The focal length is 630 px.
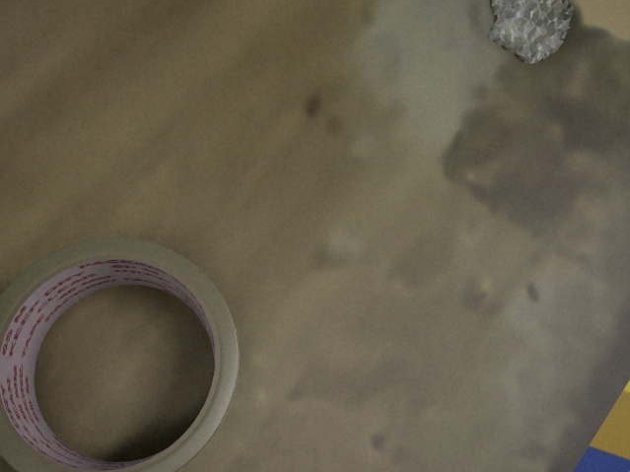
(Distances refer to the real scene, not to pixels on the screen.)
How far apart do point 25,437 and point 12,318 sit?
0.042 metres

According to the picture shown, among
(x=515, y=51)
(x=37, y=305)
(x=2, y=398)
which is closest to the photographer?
(x=2, y=398)

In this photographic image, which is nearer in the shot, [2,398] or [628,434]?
[2,398]

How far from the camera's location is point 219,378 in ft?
0.759

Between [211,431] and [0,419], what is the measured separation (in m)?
0.072

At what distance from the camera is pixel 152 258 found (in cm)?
24.0

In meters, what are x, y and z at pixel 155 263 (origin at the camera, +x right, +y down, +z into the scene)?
(-0.061, 0.011, 0.239)

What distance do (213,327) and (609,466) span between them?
260 mm

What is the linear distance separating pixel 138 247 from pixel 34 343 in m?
0.066

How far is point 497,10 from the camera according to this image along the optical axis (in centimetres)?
35.2

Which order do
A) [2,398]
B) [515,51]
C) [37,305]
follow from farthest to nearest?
[515,51] → [37,305] → [2,398]

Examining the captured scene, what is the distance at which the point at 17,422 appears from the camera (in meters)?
0.223

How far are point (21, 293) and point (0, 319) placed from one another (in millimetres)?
11

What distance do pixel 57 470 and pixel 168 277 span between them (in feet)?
0.256

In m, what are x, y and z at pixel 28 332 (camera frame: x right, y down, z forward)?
(-0.113, 0.038, 0.247)

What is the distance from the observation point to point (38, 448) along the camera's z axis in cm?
22.0

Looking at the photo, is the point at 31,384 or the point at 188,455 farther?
the point at 31,384

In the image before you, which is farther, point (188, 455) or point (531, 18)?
point (531, 18)

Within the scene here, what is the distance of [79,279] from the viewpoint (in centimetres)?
25.2

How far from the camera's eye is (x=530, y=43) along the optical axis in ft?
1.137

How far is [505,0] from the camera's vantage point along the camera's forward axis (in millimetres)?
354

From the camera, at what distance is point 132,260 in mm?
239

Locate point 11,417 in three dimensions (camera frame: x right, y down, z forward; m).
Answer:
(-0.107, 0.064, 0.219)
